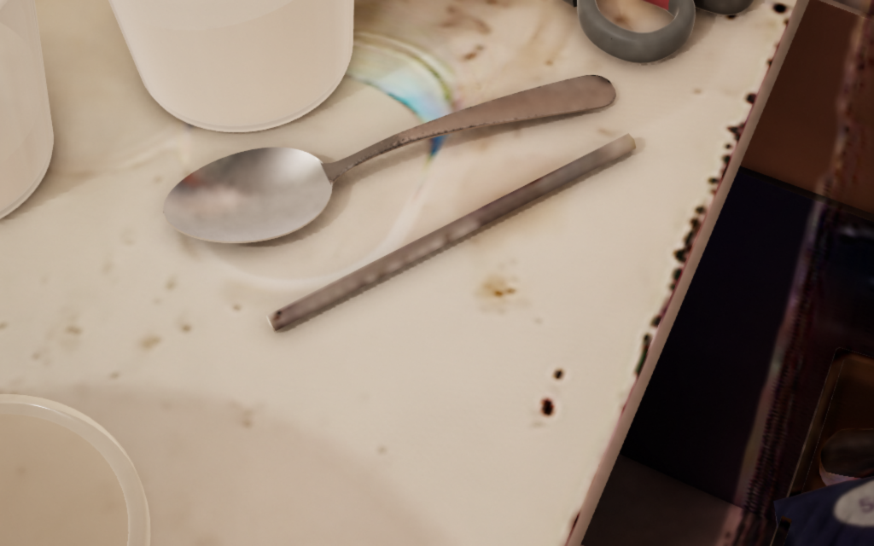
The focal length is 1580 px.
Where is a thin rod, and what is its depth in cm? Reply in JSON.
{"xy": [453, 234], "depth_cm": 54.9}
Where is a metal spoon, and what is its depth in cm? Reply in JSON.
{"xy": [258, 177], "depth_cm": 56.8}
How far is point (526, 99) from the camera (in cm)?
57.9
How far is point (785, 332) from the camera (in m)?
1.182
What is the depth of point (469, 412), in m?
0.514
